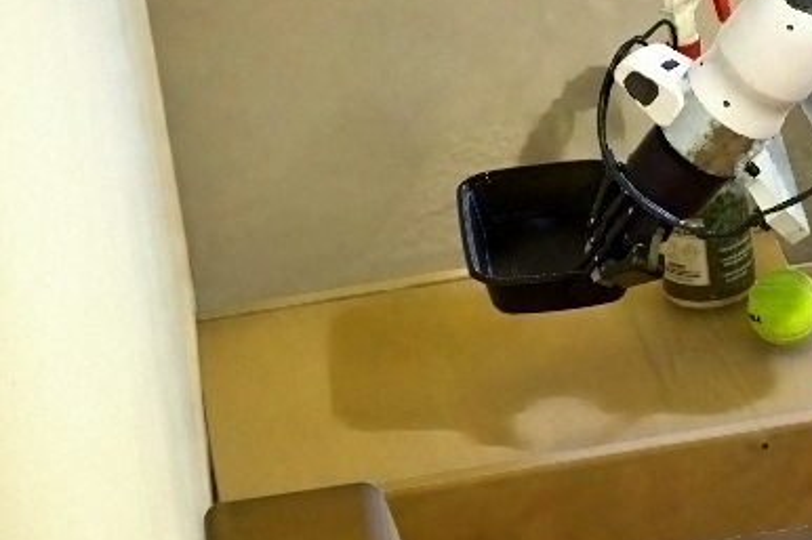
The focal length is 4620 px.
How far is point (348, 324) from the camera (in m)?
4.172
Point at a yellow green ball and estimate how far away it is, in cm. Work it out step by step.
Position in the image: (800, 312)
Opposite edges: (784, 269), (784, 344)
Apparent span = 344 - 269 = 75 px
Physical span ≈ 6.6 cm
Depth = focal length × physical span / apparent span = 4620 × 6.6 / 75 = 406.6 cm
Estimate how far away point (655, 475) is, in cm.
391.9
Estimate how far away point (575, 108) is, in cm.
429.4
